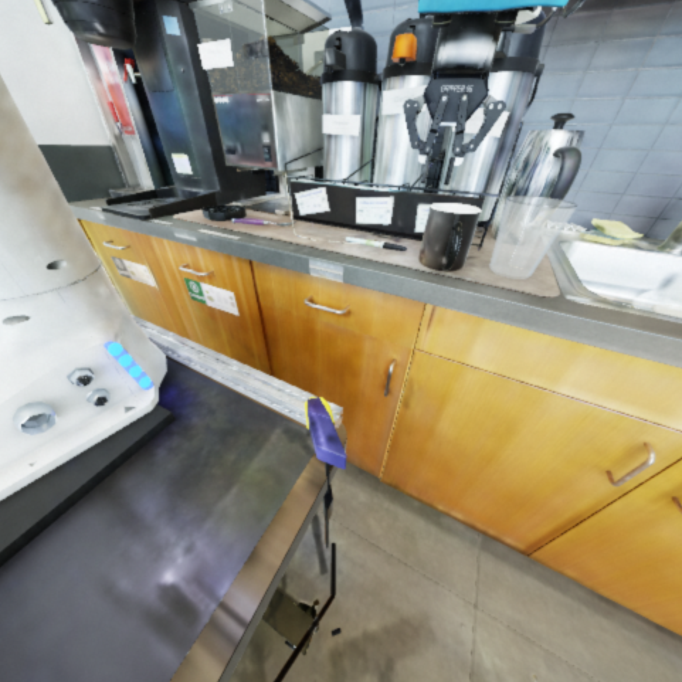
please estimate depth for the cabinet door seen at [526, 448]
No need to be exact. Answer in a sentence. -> It's roughly 21in from the lens.
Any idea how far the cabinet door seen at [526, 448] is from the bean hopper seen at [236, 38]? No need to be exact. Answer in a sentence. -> They're about 43in apart.
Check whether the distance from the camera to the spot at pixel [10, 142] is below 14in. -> yes
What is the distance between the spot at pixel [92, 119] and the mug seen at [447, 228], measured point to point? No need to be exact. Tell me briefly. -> Approximately 48in.
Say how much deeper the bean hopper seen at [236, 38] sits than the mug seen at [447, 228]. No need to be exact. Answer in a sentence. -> I'd say 6in.
